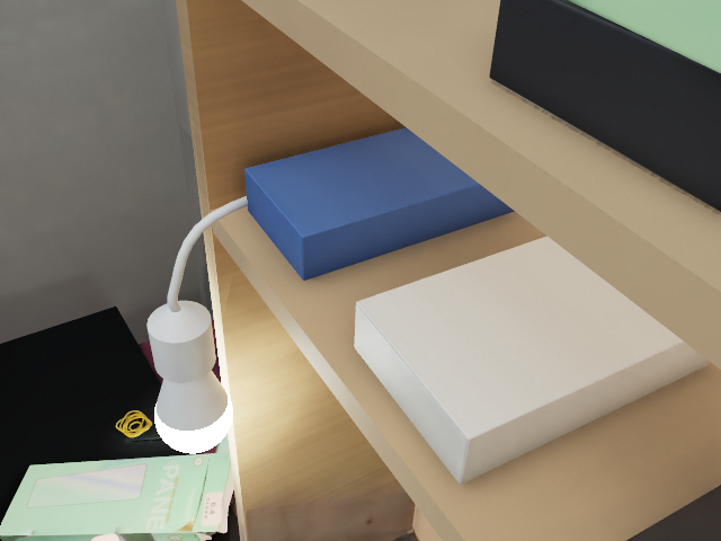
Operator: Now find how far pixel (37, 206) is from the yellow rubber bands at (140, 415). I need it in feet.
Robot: 2.7
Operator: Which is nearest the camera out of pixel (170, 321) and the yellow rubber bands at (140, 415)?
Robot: pixel (170, 321)
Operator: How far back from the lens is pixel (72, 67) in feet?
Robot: 4.7
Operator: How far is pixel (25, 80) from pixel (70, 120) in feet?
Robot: 0.4
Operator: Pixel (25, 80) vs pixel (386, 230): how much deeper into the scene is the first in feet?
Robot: 3.3
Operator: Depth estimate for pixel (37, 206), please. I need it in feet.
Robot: 5.1
